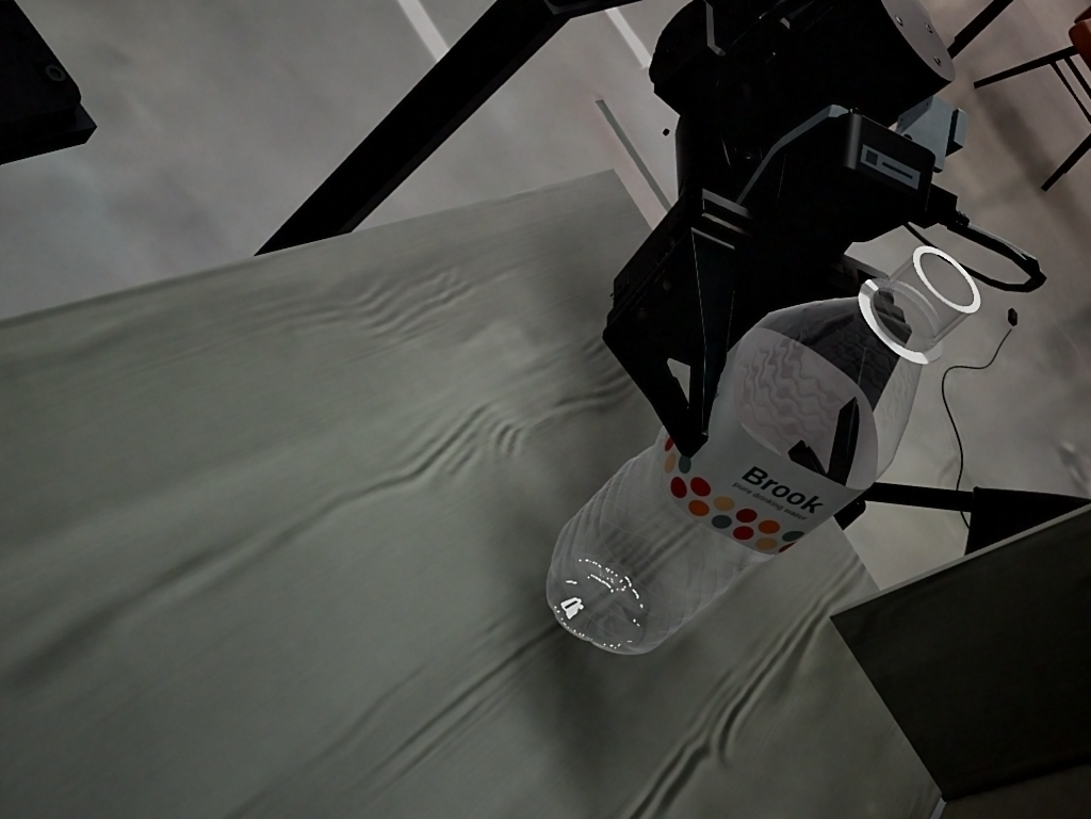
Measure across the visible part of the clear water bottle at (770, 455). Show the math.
Real span ≈ 6.0 cm
Edges: (713, 398), (832, 516)
Apparent span = √((832 - 713)² + (516 - 398)²) = 168 px
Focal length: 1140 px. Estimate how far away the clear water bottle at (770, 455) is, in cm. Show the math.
Depth = focal length · real span / apparent span = 1140 · 6.0 / 168 = 40.7 cm
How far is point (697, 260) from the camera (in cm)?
42.3
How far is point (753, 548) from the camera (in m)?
0.429
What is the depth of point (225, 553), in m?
0.442
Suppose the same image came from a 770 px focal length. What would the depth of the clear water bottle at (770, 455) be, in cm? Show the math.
Depth = focal length · real span / apparent span = 770 · 6.0 / 168 = 27.5 cm
